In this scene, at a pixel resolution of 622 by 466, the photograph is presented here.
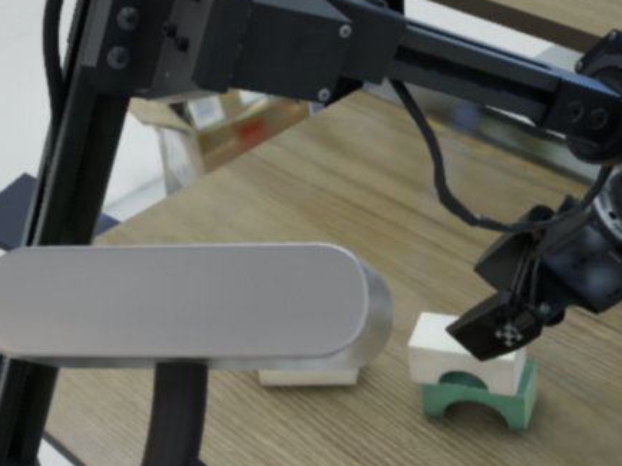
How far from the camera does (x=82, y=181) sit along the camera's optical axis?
1.425 ft

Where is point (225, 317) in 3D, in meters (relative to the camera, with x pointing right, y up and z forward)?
(-0.018, -0.018, 0.256)

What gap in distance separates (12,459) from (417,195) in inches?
18.88

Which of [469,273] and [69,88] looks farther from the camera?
[469,273]

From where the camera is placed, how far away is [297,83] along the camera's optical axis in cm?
39.5

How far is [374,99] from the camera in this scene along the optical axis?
1022 mm

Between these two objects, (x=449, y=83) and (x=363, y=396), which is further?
(x=363, y=396)

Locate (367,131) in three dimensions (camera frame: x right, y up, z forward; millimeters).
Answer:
(45, 81, 983)

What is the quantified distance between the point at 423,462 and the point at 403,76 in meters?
0.298

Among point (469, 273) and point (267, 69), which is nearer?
point (267, 69)

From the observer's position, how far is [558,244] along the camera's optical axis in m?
0.610

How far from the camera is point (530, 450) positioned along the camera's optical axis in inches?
26.96

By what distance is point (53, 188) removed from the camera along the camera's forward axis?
1.392 ft

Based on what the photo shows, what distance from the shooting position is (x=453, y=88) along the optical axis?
0.471m

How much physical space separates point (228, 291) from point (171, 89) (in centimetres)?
15.4

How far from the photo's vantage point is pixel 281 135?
99.4 cm

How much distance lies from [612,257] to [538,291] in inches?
1.61
